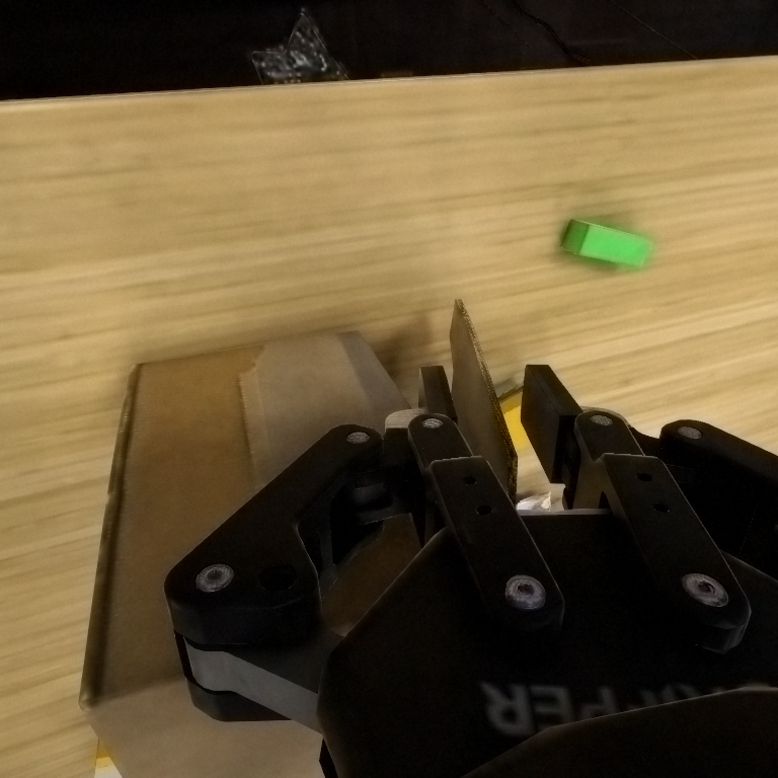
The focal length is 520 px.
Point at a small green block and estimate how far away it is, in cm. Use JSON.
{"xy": [600, 242], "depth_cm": 27.3}
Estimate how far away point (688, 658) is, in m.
0.070
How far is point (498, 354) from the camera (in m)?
0.308
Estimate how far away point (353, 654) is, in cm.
7.1
